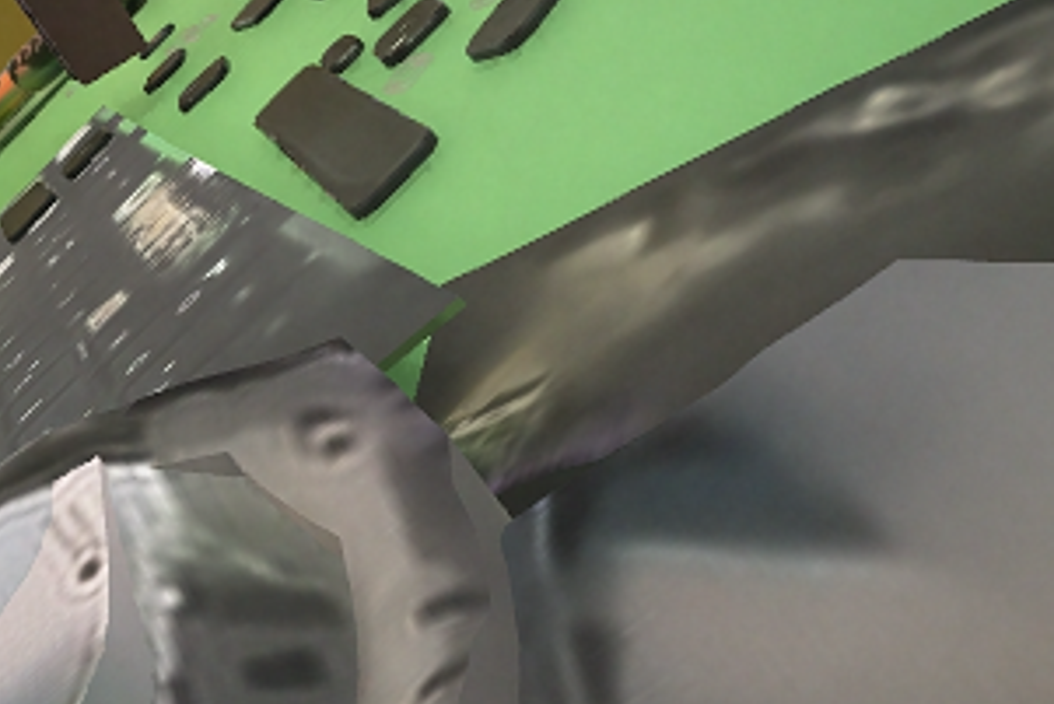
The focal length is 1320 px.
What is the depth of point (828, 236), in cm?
10.8
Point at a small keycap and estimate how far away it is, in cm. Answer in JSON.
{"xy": [505, 29], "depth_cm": 20.4}
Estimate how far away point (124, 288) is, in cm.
22.5
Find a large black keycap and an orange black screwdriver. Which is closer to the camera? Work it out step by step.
Large black keycap: pixel (362, 148), depth ≈ 21.2 cm
Orange black screwdriver: pixel (5, 92), depth ≈ 52.6 cm
Compare the depths: 21.2 < 52.6
Closer: large black keycap
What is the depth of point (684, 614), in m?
0.079
